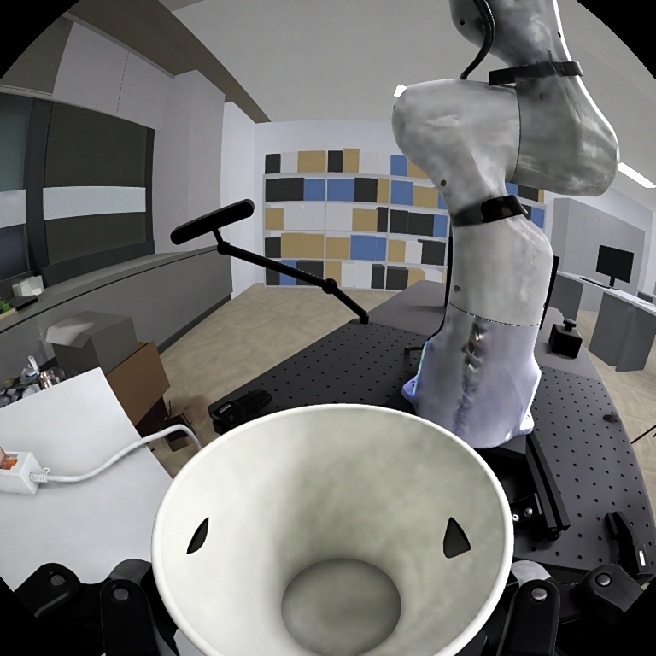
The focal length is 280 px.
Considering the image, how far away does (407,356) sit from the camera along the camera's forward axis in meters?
0.54

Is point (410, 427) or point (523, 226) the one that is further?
point (523, 226)

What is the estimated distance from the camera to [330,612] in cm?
8.9

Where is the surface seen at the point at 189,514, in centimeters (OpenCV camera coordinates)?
(-4.1, 5.5, 6.4)

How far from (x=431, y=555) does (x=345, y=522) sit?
4.7 cm

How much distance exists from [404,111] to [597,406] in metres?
0.57

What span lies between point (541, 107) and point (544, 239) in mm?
125

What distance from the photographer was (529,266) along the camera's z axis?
20.3 centimetres

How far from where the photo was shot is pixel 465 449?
7.1 cm

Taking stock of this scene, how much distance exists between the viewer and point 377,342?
0.60m

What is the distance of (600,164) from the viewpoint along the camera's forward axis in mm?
140

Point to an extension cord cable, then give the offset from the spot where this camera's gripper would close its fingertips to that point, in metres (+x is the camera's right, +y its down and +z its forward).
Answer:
(69,478), offset (-0.337, 0.125, 0.136)

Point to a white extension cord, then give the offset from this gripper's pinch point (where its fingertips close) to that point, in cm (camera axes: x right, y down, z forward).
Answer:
[40,471], offset (-40.6, 13.1, 12.7)

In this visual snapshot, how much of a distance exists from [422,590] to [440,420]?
229 millimetres

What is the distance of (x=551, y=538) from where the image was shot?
0.530ft

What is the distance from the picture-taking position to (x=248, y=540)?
0.09m

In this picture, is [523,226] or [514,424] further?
[514,424]

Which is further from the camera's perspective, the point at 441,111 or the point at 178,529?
the point at 441,111

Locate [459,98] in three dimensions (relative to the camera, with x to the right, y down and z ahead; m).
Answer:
(0.117, -0.203, 0.174)

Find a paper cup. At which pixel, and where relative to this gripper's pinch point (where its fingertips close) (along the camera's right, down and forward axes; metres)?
(318, 482), offset (-0.005, -0.007, 0.021)
